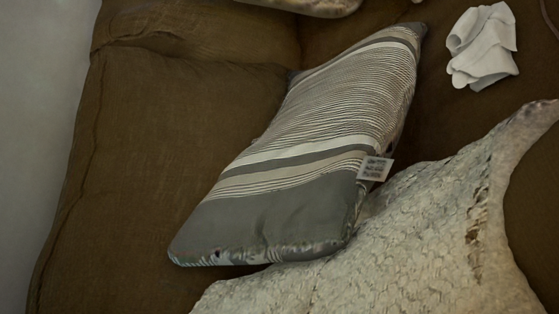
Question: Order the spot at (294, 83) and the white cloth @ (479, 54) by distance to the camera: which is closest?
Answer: Looks like the white cloth @ (479, 54).

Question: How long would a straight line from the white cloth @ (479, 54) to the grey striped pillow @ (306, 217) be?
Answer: Close to 43.0 centimeters.

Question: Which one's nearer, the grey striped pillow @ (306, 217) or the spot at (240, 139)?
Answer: The grey striped pillow @ (306, 217) is closest.

